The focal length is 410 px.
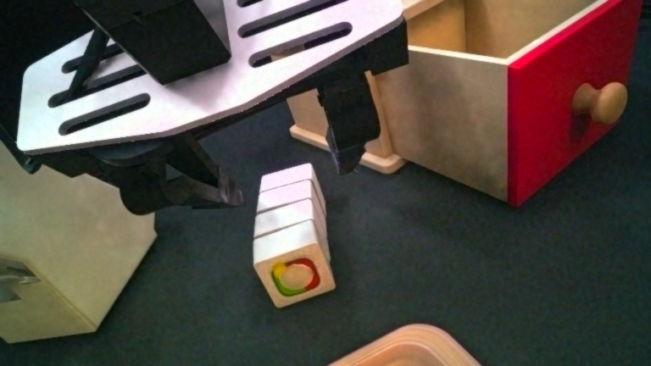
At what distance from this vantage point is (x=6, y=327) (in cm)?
26.3

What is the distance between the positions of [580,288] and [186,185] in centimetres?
19.4

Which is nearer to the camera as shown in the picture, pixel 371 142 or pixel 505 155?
pixel 505 155

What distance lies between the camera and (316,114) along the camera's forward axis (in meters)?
0.368

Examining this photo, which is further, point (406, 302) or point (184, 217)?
point (184, 217)

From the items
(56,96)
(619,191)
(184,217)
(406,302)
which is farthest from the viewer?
(184,217)

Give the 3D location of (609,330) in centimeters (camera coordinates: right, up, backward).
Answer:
(11.9, -6.2, -17.1)

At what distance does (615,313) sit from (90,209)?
0.985 ft

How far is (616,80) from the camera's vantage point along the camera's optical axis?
0.250m

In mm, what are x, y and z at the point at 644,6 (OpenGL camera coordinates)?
(325, 180, -415)

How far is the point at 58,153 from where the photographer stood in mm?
158

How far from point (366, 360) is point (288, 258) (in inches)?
2.58

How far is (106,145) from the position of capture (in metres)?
0.152

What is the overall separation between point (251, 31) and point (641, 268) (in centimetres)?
20.6

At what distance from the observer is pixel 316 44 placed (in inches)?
6.21

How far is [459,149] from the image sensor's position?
0.831 ft

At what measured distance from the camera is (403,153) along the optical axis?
30.8 cm
